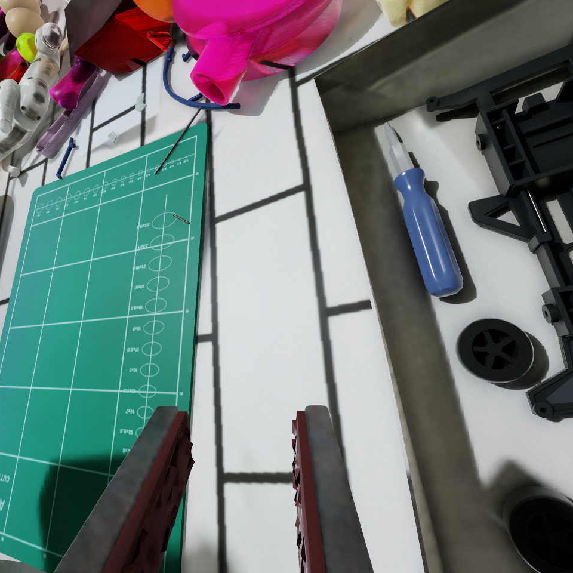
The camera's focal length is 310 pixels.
Operator: to point at the white toy horse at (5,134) how must the gripper move in left right and up down
Use m.
Robot: 0.283 m to the left; 0.121 m up
Operator: fingers to the black wheel at (562,539) how far
Use m.
Robot: 0.110 m
Operator: Before grasping the green cutting mat at (79,253), should you move the gripper right?
Robot: No
Operator: From the wrist cam's point of view, where is the blue handled screwdriver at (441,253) relative to the gripper's aim, horizontally and vertically? Use m.
Robot: 0.077 m to the right; 0.034 m up
Operator: What offset, measured in the gripper's frame, separates the fingertips from the point at (275,32)? Use m.
Robot: 0.007 m to the right; 0.156 m up; 0.170 m forward
Operator: How far is the point at (514,86) laterally from where the fingertips are? Use m.
Robot: 0.120 m to the right
